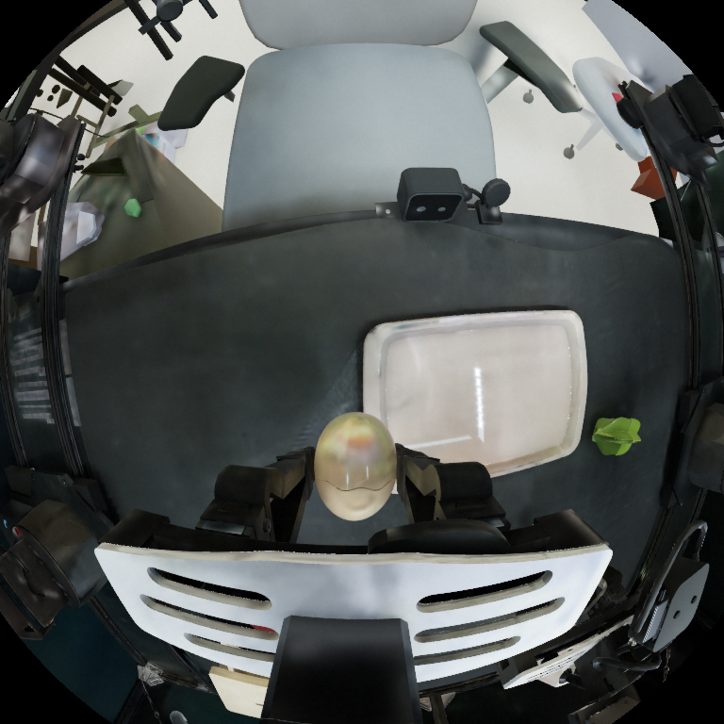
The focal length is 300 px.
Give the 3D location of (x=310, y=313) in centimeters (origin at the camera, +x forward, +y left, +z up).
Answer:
(24.3, 4.2, 4.0)

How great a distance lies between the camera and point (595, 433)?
0.24m

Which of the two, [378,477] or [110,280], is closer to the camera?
[378,477]

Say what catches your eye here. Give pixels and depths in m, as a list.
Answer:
- toy egg [369, 465]: 0.133 m

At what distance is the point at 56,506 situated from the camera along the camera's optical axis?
20.0cm

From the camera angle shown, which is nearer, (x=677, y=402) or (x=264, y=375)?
(x=264, y=375)

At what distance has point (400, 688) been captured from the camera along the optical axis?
32mm

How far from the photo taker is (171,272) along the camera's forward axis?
23.4cm

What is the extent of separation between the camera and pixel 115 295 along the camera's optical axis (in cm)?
23.3

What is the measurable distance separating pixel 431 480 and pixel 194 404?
230mm

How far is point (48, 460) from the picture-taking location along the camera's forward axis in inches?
9.75

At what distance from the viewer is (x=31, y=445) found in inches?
9.62

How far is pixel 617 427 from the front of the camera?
0.23 m

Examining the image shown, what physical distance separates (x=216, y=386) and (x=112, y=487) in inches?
8.34

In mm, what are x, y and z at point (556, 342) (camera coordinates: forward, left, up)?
(250, -187, 19)

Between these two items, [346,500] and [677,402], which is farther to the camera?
[677,402]

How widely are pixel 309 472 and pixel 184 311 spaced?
0.627 feet

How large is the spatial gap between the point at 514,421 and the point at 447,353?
0.314 ft
